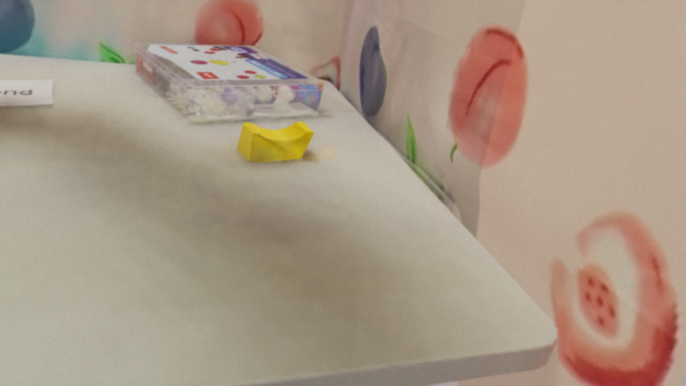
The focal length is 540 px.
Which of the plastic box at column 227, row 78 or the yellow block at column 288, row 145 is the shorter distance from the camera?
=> the yellow block
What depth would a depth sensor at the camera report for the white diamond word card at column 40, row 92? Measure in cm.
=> 56.3 centimetres
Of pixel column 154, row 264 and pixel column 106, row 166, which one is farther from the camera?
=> pixel column 106, row 166
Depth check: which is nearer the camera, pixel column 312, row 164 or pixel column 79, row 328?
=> pixel column 79, row 328
